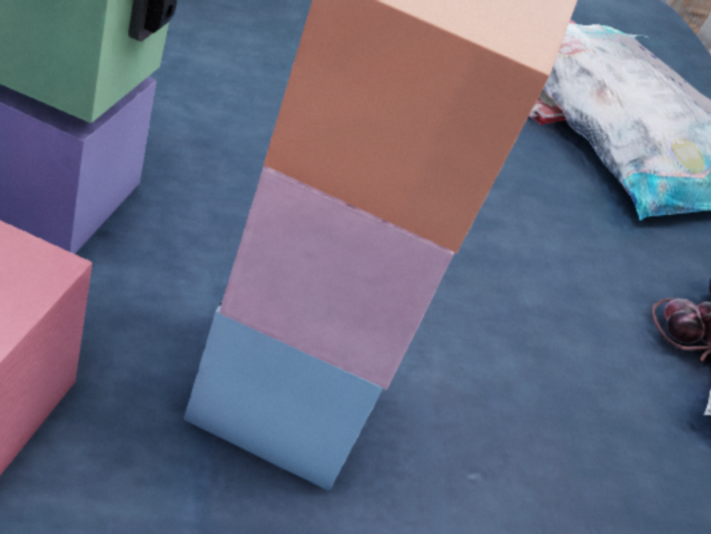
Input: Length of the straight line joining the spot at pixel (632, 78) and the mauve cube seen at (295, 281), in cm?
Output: 45
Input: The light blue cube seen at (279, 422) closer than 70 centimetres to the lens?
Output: yes
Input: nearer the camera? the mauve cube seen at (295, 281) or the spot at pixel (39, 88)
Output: mauve cube seen at (295, 281)
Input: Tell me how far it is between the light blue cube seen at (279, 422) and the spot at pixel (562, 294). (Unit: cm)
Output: 23
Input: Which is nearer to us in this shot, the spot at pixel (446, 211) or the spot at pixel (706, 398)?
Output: spot at pixel (446, 211)
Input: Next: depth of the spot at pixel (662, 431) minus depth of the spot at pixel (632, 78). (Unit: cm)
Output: -21
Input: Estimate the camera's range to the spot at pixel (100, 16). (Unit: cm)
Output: 35
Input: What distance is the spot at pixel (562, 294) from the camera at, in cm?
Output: 53
